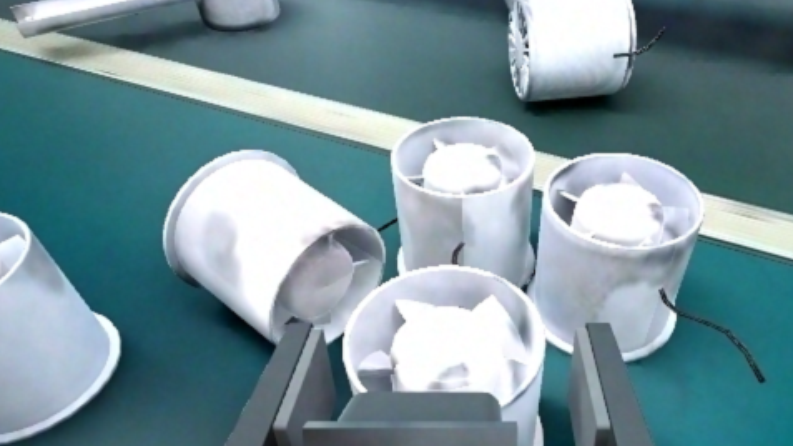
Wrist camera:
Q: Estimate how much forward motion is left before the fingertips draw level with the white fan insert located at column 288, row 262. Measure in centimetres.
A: 2.1 centimetres
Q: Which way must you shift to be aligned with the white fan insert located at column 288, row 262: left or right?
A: left
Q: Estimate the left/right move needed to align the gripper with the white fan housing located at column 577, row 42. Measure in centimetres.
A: right: 5.9 centimetres
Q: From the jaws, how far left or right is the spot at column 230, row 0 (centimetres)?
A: left: 16.2 centimetres
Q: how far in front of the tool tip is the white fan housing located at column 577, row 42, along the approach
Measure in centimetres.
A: 19.4 centimetres
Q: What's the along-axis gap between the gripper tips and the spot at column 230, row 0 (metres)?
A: 0.309 metres
